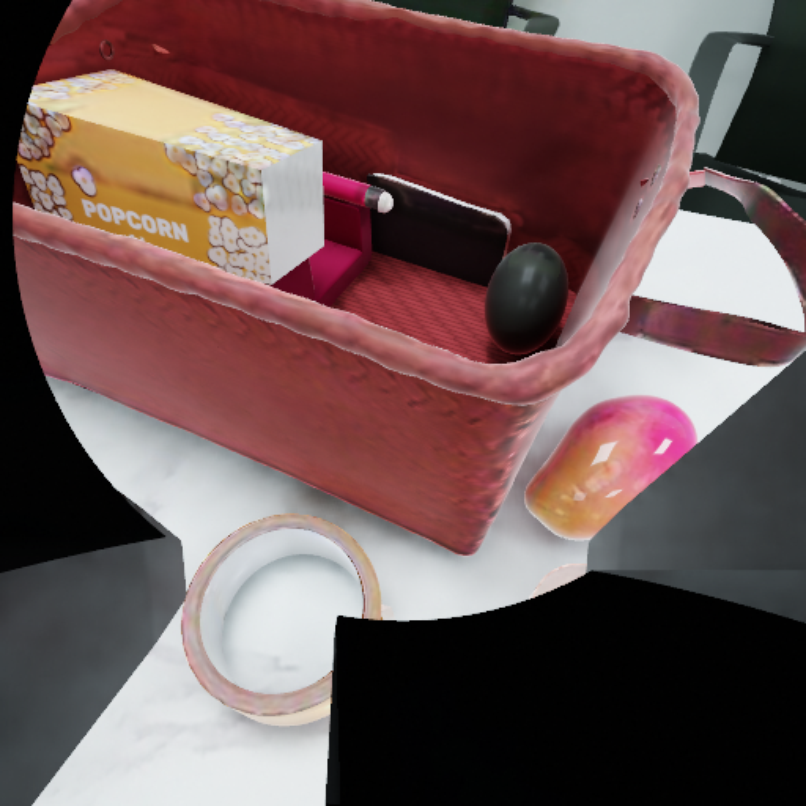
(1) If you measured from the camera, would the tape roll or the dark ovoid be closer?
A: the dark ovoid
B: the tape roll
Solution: B
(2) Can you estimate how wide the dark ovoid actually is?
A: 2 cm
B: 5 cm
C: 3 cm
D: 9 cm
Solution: B
